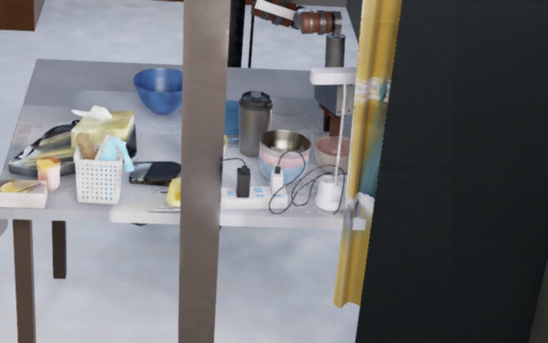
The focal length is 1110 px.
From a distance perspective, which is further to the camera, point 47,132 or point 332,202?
point 47,132

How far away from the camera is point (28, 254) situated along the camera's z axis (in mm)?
2693

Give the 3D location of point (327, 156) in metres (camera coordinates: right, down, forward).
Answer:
(0.134, -0.037, 2.801)

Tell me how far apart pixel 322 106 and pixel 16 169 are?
0.789m

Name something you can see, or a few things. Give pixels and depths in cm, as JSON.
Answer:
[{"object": "white basket", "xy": [86, 197], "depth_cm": 261.7}, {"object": "white desk lamp", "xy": [347, 74], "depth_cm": 254.7}, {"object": "small rectangular box", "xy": [21, 193], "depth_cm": 256.8}, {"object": "wooden comb", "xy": [81, 138], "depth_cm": 260.1}, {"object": "blue bowl", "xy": [155, 95], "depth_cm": 298.7}]

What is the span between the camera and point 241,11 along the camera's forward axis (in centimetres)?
373.3

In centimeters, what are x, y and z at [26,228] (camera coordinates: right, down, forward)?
(-59.3, 13.6, 265.7)

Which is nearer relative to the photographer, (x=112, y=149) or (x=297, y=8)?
(x=112, y=149)

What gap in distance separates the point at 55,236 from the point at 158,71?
2.453ft

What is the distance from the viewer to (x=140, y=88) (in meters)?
2.996

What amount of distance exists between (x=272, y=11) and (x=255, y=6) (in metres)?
0.047

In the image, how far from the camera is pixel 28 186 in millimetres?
2595

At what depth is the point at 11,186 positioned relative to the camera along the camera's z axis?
2.589 metres

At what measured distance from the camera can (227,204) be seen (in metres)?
2.642

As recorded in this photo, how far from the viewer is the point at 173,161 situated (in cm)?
280.5

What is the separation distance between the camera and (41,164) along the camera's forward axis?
263.3 centimetres

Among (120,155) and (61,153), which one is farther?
(61,153)

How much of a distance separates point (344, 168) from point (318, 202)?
0.169 metres
